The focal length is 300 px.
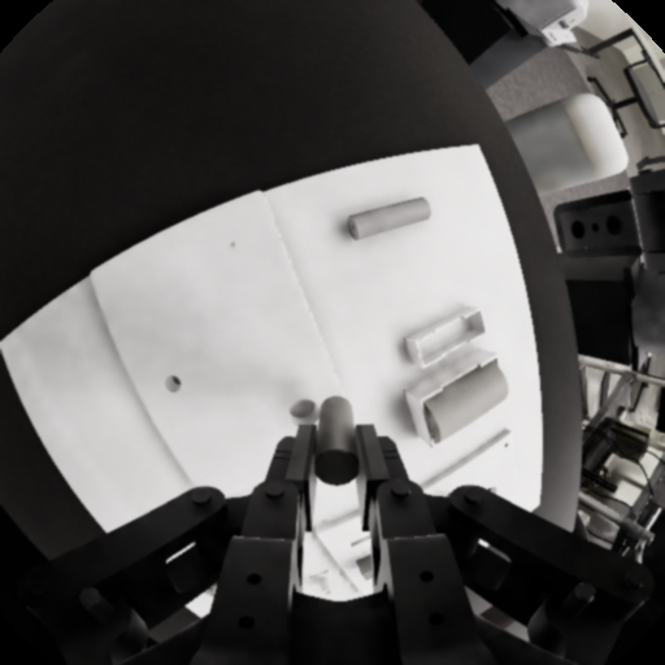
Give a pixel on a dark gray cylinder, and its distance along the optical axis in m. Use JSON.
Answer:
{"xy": [343, 469], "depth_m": 0.095}

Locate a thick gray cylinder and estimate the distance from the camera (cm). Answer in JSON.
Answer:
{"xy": [459, 412], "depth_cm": 16.1}

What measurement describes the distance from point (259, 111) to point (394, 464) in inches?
7.94

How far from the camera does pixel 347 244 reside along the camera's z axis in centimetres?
16.6

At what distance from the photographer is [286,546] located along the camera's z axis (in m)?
0.045

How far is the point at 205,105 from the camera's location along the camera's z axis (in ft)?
0.457

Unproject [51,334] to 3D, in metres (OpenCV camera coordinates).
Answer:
(-0.176, 0.001, 0.129)

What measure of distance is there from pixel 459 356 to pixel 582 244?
125 millimetres

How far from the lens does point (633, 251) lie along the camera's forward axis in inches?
2.40

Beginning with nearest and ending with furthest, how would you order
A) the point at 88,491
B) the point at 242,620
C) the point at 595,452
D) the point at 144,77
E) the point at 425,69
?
the point at 242,620 → the point at 144,77 → the point at 88,491 → the point at 425,69 → the point at 595,452

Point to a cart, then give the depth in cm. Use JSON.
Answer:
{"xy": [599, 509], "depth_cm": 51.6}

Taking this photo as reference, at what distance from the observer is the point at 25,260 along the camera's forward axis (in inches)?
4.78

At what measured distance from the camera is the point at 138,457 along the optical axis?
152mm

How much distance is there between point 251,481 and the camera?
0.513ft

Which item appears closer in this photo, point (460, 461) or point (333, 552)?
point (333, 552)

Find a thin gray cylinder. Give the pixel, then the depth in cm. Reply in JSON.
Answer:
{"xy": [364, 221], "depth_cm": 15.2}

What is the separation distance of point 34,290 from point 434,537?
0.242 meters

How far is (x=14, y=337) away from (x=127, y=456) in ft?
0.384

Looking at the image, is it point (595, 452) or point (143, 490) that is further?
point (595, 452)

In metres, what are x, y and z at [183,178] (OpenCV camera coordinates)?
(-0.087, -0.090, 0.145)

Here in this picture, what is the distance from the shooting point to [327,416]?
0.121 metres
